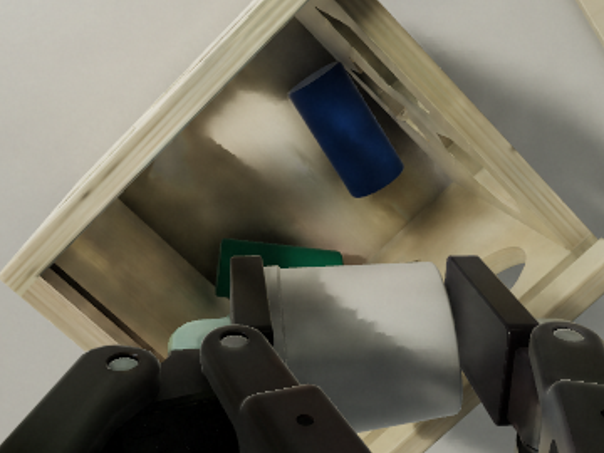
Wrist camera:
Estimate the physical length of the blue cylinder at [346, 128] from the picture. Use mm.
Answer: 61 millimetres
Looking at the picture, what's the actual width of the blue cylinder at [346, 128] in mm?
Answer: 28 millimetres
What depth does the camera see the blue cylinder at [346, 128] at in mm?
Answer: 318 millimetres
